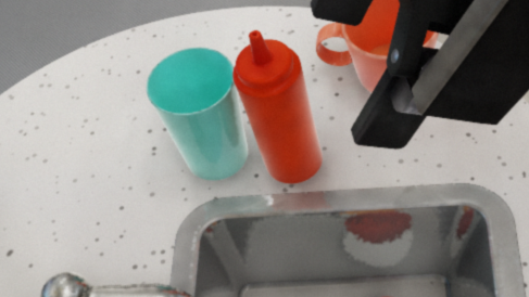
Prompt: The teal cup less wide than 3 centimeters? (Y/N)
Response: N

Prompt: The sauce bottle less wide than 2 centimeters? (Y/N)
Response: N

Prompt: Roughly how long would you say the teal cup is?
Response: Approximately 7.6 centimeters.

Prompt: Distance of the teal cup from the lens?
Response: The camera is 43.5 centimeters from the teal cup.

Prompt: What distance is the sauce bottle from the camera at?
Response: About 38.6 centimeters from the camera.

